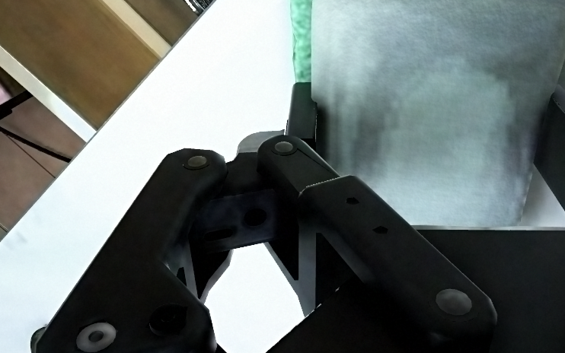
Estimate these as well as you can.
[request] Give an estimate of the distance between the spot at (x=545, y=11) and the spot at (x=75, y=218).
(A) 234 millimetres
(B) 50 millimetres
(C) 84 millimetres
(D) 140 millimetres
[reply] (A) 234 millimetres
[request] Distance of the spot at (x=75, y=218) from the lens?
(A) 145 millimetres
(B) 282 millimetres
[reply] (B) 282 millimetres
[request] For this photo, is the spot at (x=355, y=241) or the spot at (x=257, y=90) closer to the camera?
(A) the spot at (x=355, y=241)
(B) the spot at (x=257, y=90)
[reply] (A) the spot at (x=355, y=241)
[request] The spot at (x=179, y=321) and the spot at (x=368, y=160): which one is nearer to the camera?
(A) the spot at (x=368, y=160)
(B) the spot at (x=179, y=321)
[reply] (B) the spot at (x=179, y=321)
[request] Tell me the distance between the camera and the spot at (x=545, y=11).
(A) 135 millimetres
(B) 77 millimetres
(C) 236 millimetres
(D) 413 millimetres
[reply] (A) 135 millimetres
[request] Please report the distance between the lens and the spot at (x=133, y=79).
(A) 690 millimetres
(B) 257 millimetres
(C) 421 millimetres
[reply] (C) 421 millimetres
